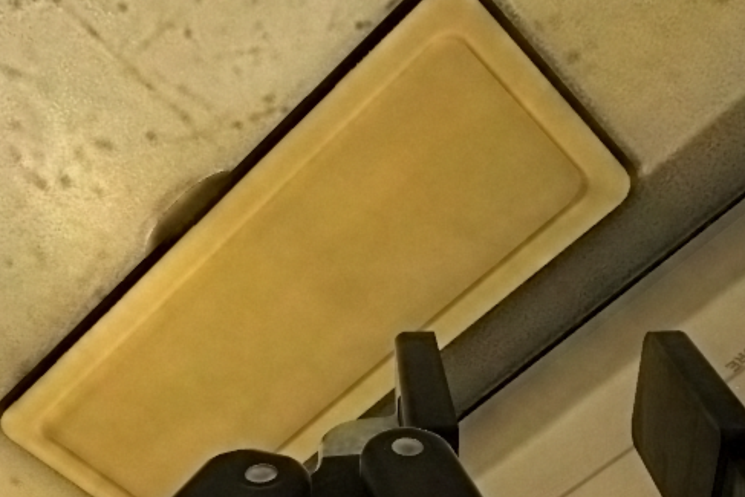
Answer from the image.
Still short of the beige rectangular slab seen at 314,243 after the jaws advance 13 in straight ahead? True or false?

False.

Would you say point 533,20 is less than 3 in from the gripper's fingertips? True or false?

False.

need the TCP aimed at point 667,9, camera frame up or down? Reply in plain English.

Seen from the hand camera, aiming at point 667,9 calls for a shift up.

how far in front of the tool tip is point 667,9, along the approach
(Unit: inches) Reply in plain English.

Point 667,9 lies ahead of the gripper tips, along the gripper axis, by 5.8 in.

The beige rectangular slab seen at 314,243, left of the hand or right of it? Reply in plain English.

To bring the tool in line with the beige rectangular slab seen at 314,243, nudge it left.

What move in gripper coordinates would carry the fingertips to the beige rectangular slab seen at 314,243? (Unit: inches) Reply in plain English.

The TCP reaches the beige rectangular slab seen at 314,243 after a tool-frame translation of 1.7 in left, 0.9 in down and 5.9 in forward.

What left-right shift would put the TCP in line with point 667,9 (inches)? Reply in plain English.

Measured left/right from the fingertips, point 667,9 sits 2.4 in right.

